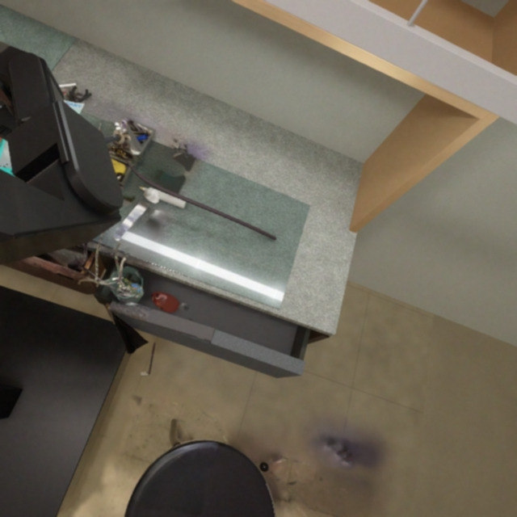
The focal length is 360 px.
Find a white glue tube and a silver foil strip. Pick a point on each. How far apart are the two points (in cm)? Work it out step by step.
White glue tube: at (156, 196), depth ≈ 80.8 cm
Silver foil strip: at (134, 218), depth ≈ 78.4 cm
Gap in the image plane ≈ 6.6 cm
Depth gap = 80.8 − 78.4 = 2.4 cm
Total distance = √(gap in the image plane² + depth gap²) = √(6.6² + 2.4²) = 7.0 cm
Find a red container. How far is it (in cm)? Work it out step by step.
Position in the image: (157, 299)
Edge pixels: (151, 294), (177, 308)
Span in the image = √((177 − 151)² + (308 − 294)²) = 30 px
Physical span ≈ 7.2 cm
Distance = focal length × physical span ÷ span in the image = 360 × 7.2 ÷ 30 = 86.4 cm
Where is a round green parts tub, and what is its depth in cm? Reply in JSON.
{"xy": [128, 270], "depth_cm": 81.6}
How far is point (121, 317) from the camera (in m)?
0.846
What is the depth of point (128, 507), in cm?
83.4
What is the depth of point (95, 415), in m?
1.090
